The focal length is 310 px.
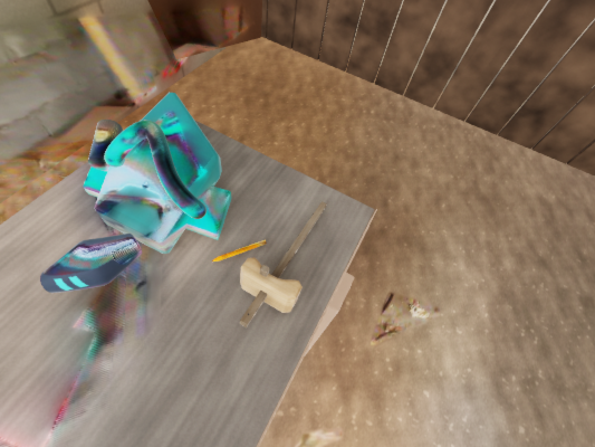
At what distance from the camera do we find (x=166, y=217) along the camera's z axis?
1.621 ft

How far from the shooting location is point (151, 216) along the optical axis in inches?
19.38

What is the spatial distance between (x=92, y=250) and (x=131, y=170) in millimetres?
214

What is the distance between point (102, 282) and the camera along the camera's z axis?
1.235 feet

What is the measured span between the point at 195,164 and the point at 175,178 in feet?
0.452

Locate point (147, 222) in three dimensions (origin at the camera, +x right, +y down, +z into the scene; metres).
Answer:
(-0.236, -0.001, 0.486)

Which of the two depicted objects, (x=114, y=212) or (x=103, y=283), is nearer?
(x=103, y=283)

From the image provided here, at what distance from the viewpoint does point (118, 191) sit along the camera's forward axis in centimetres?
51.1

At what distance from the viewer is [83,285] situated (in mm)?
369

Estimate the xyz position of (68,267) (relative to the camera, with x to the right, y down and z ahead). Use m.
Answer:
(-0.265, 0.051, 0.358)

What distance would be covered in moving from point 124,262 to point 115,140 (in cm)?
19.0

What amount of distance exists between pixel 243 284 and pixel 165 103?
0.415 meters

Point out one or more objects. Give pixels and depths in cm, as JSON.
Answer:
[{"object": "wooden marking gauge", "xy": [251, 269], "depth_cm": 46.8}]

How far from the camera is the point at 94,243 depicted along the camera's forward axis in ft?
1.235

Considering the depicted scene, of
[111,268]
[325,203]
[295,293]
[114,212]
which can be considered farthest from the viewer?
[325,203]

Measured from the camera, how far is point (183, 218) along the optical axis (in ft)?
1.732

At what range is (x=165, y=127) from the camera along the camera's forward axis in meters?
0.596

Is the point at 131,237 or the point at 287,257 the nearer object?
the point at 131,237
